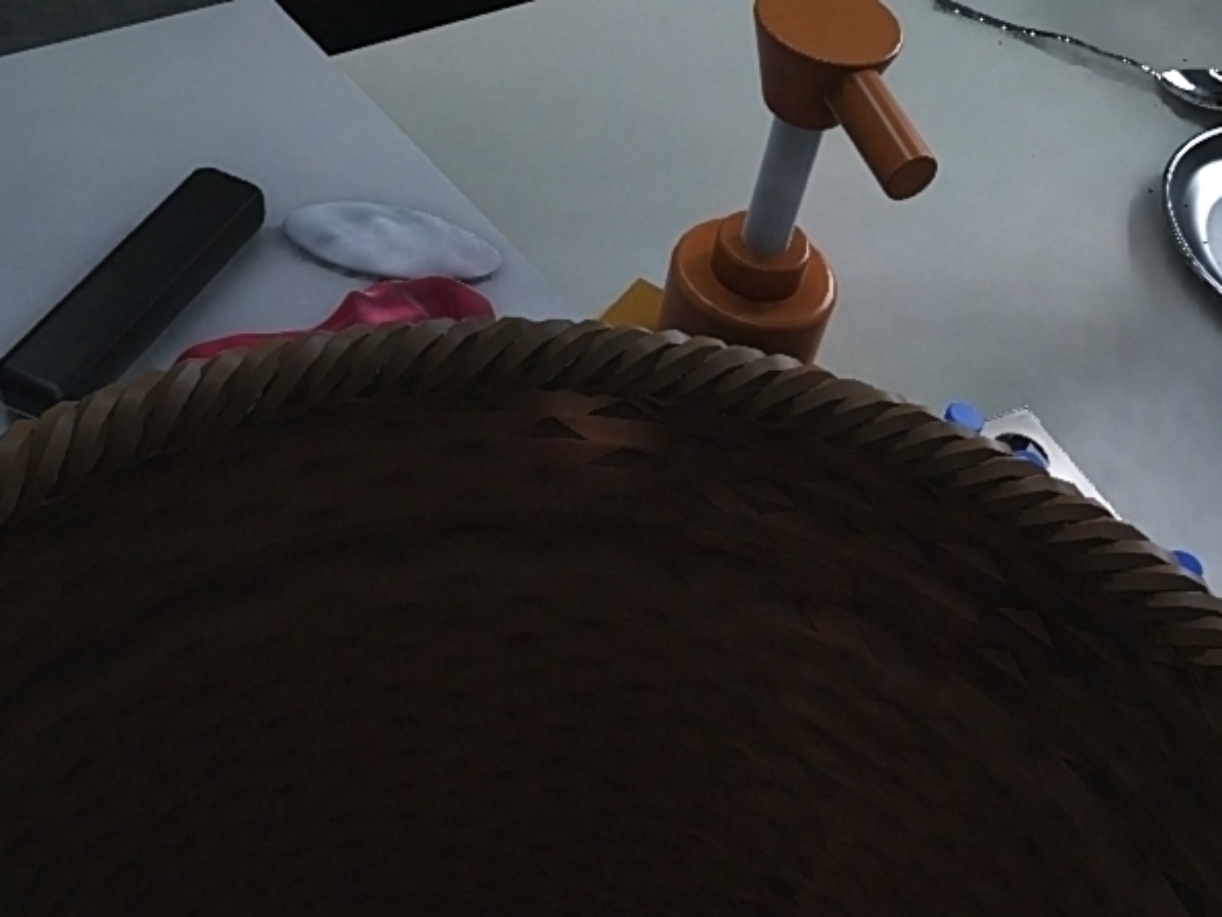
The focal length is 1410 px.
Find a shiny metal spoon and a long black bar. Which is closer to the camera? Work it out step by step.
Shiny metal spoon: at (1194, 91), depth ≈ 83.0 cm
Long black bar: at (168, 283), depth ≈ 53.8 cm
Depths: 53.8 < 83.0
Closer to the camera: long black bar
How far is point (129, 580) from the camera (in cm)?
24.7
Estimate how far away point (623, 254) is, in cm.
64.8
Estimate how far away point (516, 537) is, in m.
0.29
